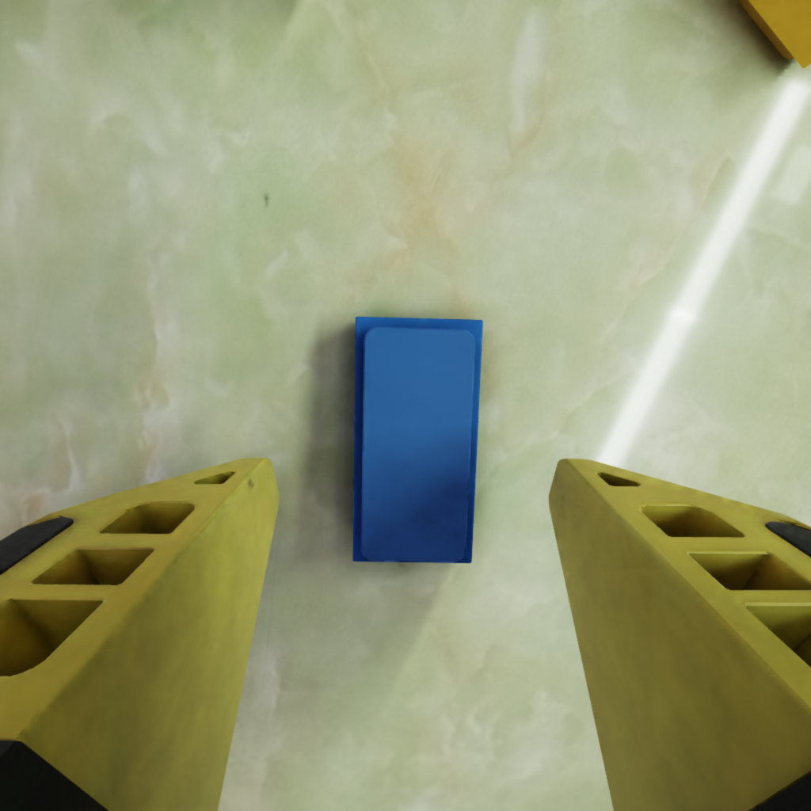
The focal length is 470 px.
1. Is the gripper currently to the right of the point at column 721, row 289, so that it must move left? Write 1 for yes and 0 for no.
0
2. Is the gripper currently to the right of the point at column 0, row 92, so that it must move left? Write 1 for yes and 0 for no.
1
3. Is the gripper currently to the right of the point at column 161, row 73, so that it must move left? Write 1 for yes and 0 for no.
1
